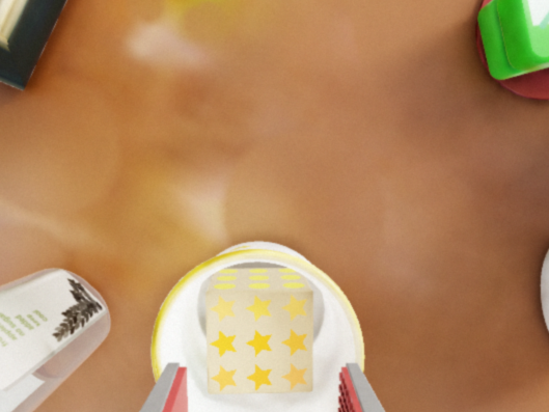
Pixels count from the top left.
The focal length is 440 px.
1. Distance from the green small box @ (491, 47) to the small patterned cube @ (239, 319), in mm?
~228 millimetres
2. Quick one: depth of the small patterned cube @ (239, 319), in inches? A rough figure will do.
~9 inches
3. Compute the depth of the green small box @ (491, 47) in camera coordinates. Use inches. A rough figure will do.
~11 inches
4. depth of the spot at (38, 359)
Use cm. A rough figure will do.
~20 centimetres
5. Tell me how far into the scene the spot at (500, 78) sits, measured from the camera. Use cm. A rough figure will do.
~28 centimetres
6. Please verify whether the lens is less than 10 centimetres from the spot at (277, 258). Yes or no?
no
